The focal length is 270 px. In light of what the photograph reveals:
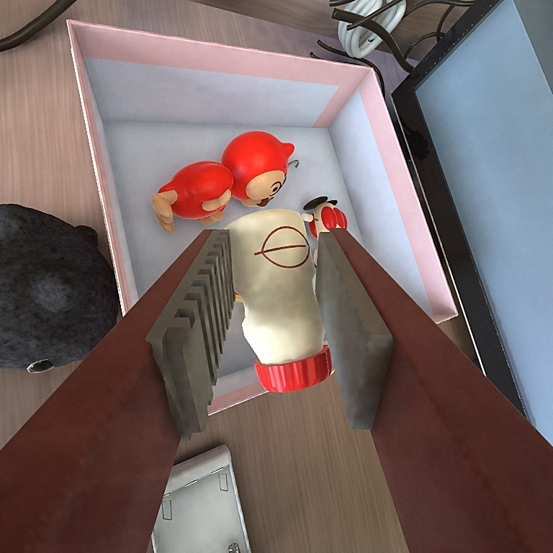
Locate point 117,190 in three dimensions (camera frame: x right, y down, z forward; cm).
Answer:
(-10.5, -5.7, 17.8)

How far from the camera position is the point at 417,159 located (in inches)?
10.70

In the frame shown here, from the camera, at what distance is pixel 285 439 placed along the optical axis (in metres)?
0.188

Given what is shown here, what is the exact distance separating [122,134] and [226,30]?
0.496ft

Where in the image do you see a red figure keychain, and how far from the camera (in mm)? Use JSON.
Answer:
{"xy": [243, 178], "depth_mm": 172}

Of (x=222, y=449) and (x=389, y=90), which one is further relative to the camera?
(x=389, y=90)

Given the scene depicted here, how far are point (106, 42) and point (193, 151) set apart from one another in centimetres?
7.4

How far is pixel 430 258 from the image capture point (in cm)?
18.9

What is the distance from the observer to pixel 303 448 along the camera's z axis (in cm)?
19.1

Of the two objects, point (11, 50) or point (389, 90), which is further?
point (389, 90)

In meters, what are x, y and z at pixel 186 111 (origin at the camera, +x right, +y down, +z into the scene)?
(-0.065, -0.119, 0.194)

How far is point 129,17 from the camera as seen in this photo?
21.3 centimetres

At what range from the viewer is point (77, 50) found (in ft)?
0.413

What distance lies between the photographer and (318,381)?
6.5 centimetres

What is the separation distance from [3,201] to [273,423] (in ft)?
0.715

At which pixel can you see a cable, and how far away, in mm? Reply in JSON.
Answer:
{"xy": [44, 19], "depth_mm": 177}

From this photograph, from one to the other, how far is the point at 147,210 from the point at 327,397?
188 millimetres

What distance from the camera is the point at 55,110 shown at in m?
0.179

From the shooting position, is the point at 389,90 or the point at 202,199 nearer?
the point at 202,199
